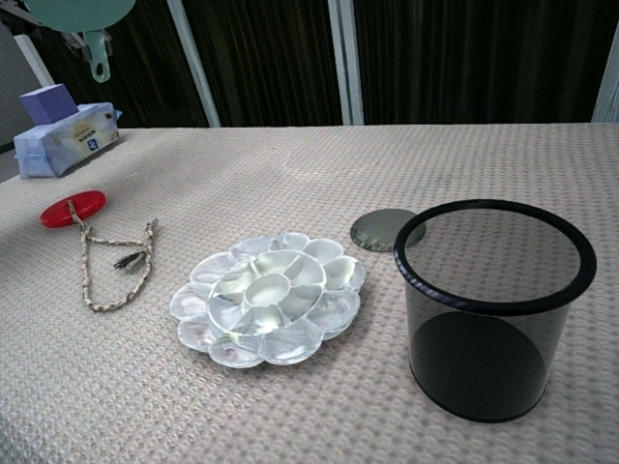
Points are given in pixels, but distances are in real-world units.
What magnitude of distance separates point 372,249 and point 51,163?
734 mm

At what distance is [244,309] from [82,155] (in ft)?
2.313

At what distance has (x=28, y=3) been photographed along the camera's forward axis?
1.154ft

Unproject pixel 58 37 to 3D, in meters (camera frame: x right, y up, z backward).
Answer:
(-0.302, 0.235, -0.437)

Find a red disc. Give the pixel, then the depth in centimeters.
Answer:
[83,208], 55.2 centimeters

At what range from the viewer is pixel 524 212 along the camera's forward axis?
0.660ft

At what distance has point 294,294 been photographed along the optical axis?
0.312 meters

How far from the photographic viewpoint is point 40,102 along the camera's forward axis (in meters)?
0.771

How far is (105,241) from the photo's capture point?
1.541 ft

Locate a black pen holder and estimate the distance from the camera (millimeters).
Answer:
(456, 269), 245 millimeters

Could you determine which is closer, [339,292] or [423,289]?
[423,289]

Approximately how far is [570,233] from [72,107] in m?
0.975

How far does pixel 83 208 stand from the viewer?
552mm

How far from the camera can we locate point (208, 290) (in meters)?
0.334

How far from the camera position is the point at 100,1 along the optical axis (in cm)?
39.8

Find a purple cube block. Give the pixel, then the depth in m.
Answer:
(50, 111), 0.790 m

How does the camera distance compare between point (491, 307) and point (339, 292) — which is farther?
point (339, 292)

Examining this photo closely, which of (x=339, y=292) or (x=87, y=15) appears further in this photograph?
(x=87, y=15)

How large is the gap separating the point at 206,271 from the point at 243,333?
0.307 ft

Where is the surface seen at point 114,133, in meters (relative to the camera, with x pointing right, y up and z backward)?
(-0.477, 0.240, -0.887)

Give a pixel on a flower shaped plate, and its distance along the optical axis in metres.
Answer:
[238,293], 0.318 metres
